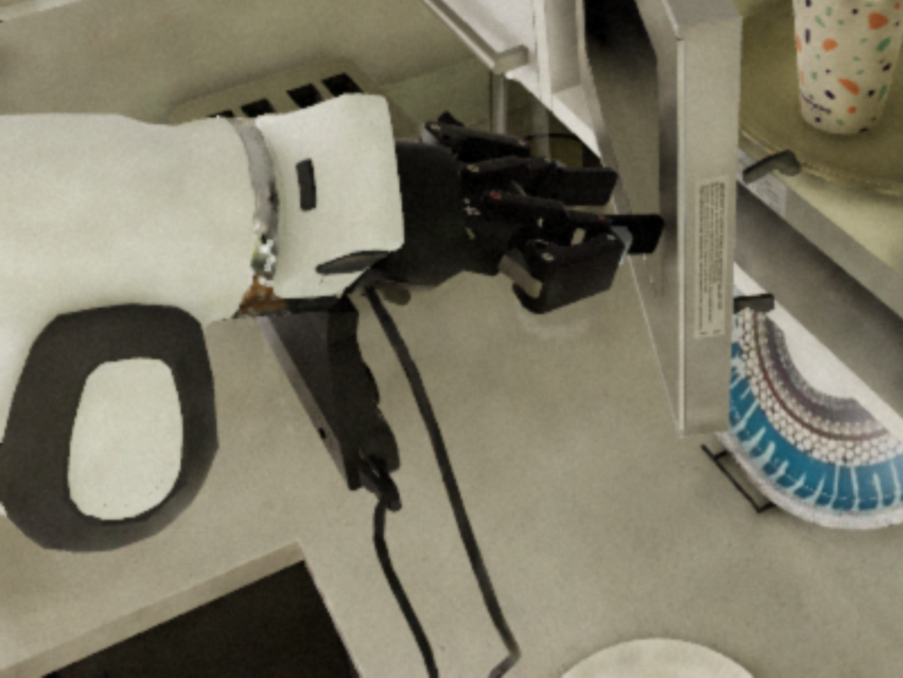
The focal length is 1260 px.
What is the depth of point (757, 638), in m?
1.217
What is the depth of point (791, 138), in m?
0.871
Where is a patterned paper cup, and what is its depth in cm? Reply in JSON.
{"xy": [838, 16], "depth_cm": 80.3}
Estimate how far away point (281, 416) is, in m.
1.483
